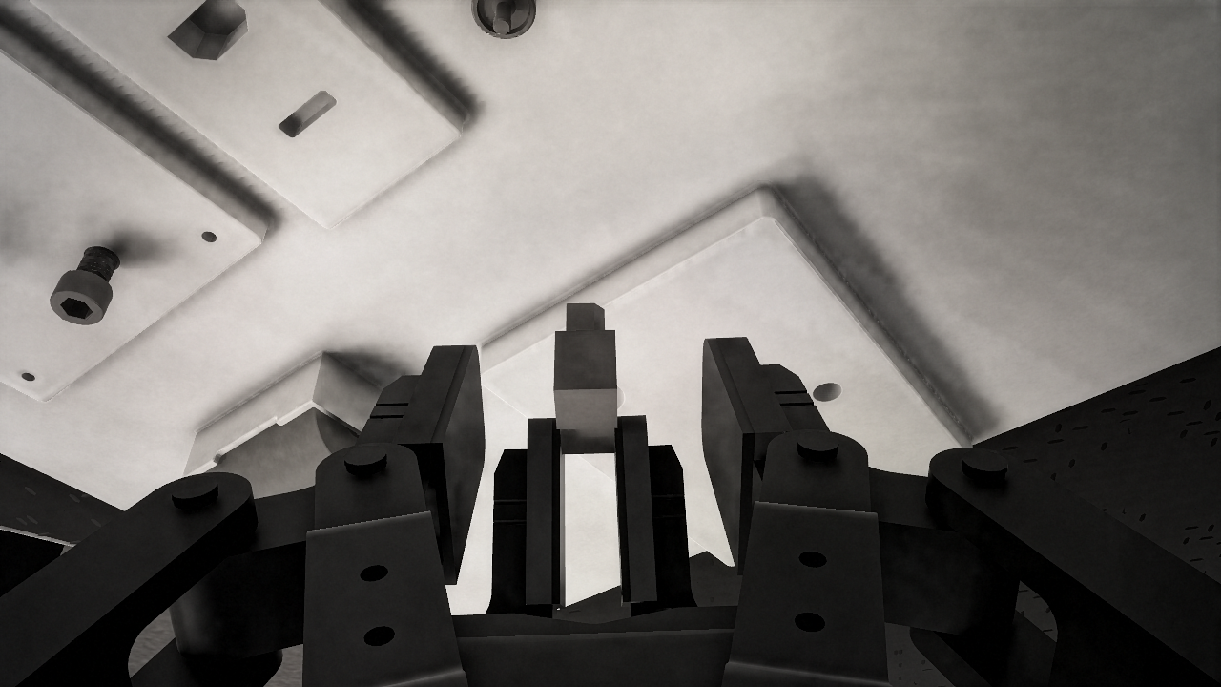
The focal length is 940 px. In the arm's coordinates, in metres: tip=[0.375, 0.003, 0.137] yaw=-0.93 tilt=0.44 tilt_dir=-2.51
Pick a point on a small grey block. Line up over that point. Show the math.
Small grey block: pixel (573, 346)
Spot straight below the gripper: (584, 65)
Gap right in the picture ≈ -0.004 m
Gap up in the picture ≈ -0.018 m
Picture right, in the arm's axes = (cos(yaw), sin(yaw)) = (cos(-0.93), sin(-0.93)) = (0.598, -0.802)
Picture up, in the arm's axes = (-sin(yaw), cos(yaw)) = (0.802, 0.598)
Move = gap right × picture right + gap up × picture up = -0.004 × (0.598, -0.802) + (-0.018) × (0.802, 0.598) = (-0.017, -0.008) m
Goal = tip + move = (0.375, 0.003) + (-0.017, -0.008) = (0.358, -0.005) m
Length of the move = √((-0.017)² + (-0.008)²) = 0.019 m
Lined up to begin with (within 0.02 m)? 0.019 < 0.02, so yes
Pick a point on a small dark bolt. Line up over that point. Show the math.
Small dark bolt: pixel (80, 294)
Spot straight below the gripper: (584, 65)
Gap right in the picture ≈ -0.129 m
Gap up in the picture ≈ -0.045 m
Picture right, in the arm's axes = (cos(yaw), sin(yaw)) = (cos(-0.93), sin(-0.93)) = (0.598, -0.802)
Picture up, in the arm's axes = (-sin(yaw), cos(yaw)) = (0.802, 0.598)
Move = gap right × picture right + gap up × picture up = -0.129 × (0.598, -0.802) + (-0.045) × (0.802, 0.598) = (-0.113, 0.077) m
Goal = tip + move = (0.375, 0.003) + (-0.113, 0.077) = (0.262, 0.080) m
Length of the move = √((-0.113)² + 0.077²) = 0.137 m
Lined up to begin with (within 0.02 m)? 0.137 ≥ 0.02, so no
